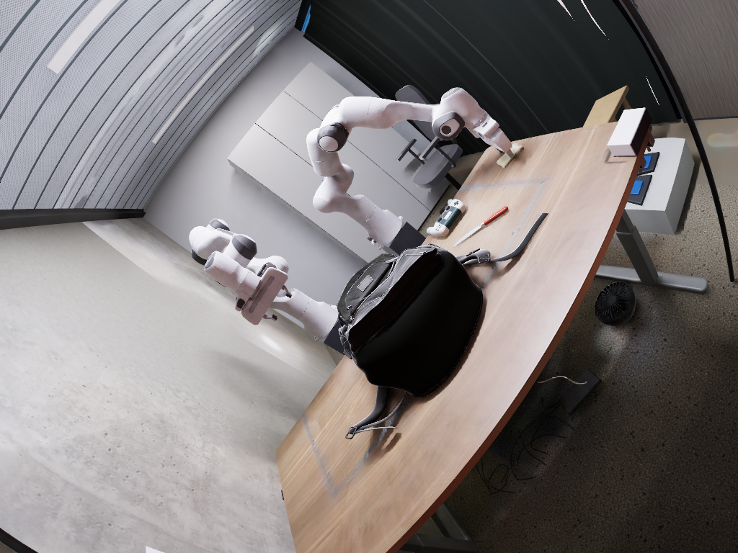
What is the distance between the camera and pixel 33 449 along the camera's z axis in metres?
0.462

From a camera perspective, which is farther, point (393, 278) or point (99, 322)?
point (99, 322)

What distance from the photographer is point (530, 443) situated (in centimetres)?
130.7

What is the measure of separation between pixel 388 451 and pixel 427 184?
2345 millimetres

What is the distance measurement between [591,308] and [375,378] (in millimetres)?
1220

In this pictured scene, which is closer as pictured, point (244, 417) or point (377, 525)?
point (377, 525)

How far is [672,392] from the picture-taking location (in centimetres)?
91.4

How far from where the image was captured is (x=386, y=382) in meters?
0.812

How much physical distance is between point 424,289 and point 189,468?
83.6 cm

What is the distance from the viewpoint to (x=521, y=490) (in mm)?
1195

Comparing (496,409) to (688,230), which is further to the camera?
(688,230)

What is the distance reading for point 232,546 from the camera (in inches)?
26.07

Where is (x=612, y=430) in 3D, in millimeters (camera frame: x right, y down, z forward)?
(928, 588, 1040)

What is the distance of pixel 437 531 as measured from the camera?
4.370ft

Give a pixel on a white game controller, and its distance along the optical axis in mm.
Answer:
(457, 207), 1153 mm

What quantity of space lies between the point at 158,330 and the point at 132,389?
0.565 metres

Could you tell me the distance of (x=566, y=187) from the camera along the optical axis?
797 mm

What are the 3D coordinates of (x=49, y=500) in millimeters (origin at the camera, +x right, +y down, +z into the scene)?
(-639, 447, 399)

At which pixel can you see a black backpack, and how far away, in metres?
(438, 314), 0.783 metres

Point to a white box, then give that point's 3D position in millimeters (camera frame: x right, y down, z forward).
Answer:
[628,140], at (597, -312, 622)
